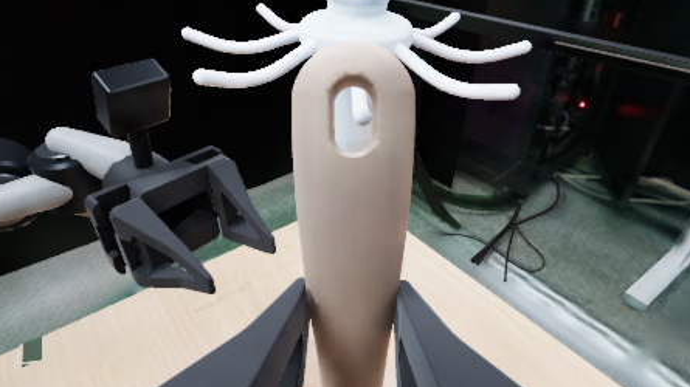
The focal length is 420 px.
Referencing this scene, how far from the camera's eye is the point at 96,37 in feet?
3.485

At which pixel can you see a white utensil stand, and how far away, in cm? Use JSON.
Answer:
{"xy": [368, 16], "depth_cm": 12.7}

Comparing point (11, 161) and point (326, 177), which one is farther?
point (11, 161)

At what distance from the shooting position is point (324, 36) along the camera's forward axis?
0.409 ft

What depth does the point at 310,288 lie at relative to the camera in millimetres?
103

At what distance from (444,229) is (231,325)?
120.2 cm

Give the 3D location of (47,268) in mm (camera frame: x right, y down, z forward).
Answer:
(-1031, 260, 1456)

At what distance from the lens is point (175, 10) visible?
3.682 feet

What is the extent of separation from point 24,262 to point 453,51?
148.5 centimetres

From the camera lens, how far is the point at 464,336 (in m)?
0.526

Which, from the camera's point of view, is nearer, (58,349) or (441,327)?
(441,327)

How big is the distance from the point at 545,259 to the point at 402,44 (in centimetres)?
155.1

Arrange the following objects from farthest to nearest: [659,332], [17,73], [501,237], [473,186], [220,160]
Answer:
1. [473,186]
2. [501,237]
3. [659,332]
4. [17,73]
5. [220,160]

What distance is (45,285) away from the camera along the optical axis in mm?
1392

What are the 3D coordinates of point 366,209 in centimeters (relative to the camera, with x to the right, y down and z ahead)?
(0.5, 0.3, 8.7)

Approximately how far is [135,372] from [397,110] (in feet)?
1.745

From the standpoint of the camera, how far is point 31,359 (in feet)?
1.648

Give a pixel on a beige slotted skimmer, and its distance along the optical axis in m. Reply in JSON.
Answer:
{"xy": [343, 253], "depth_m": 0.093}

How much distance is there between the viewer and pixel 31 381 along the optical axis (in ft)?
1.576
